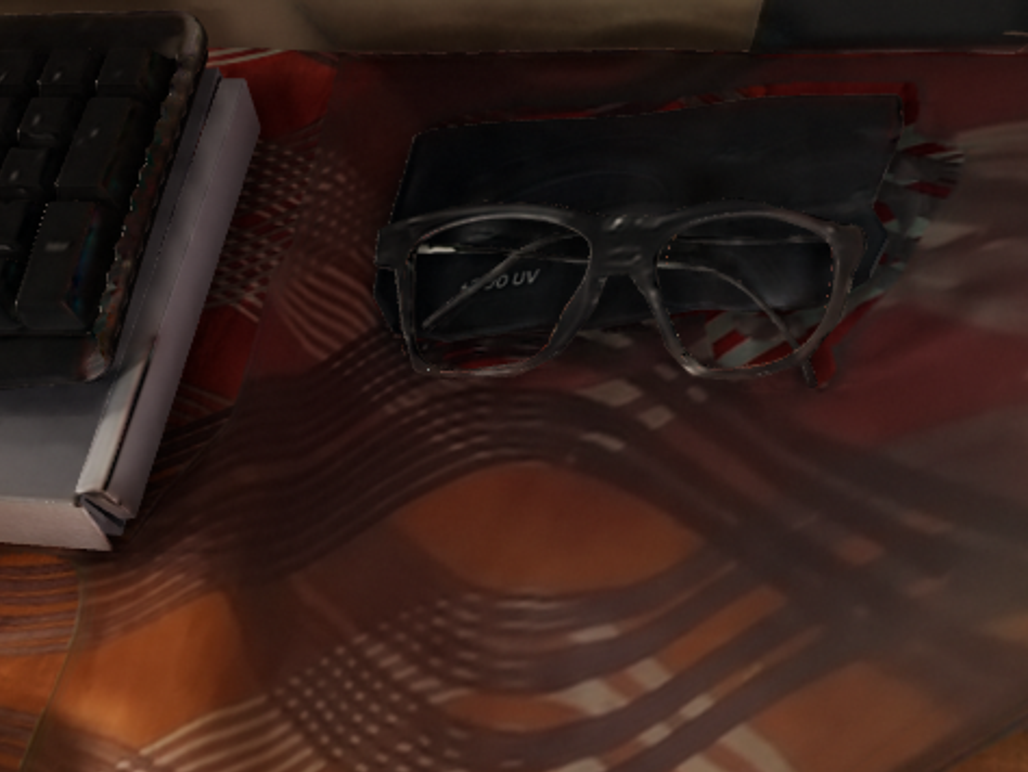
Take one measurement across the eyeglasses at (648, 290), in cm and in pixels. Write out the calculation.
Real size ≈ 13.4 cm
Edge pixels: (397, 285), (847, 294)
Size in the image = √((847 − 397)² + (294 − 285)²) = 450 px
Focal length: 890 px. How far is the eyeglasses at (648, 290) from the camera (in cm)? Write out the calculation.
Depth = focal length × real size ÷ size in the image = 890 × 13.4 ÷ 450 = 26.5 cm
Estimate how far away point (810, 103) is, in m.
0.292
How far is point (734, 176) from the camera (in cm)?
28.4
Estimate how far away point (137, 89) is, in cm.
28.0
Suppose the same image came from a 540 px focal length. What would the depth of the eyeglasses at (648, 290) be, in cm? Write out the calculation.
Depth = focal length × real size ÷ size in the image = 540 × 13.4 ÷ 450 = 16.1 cm
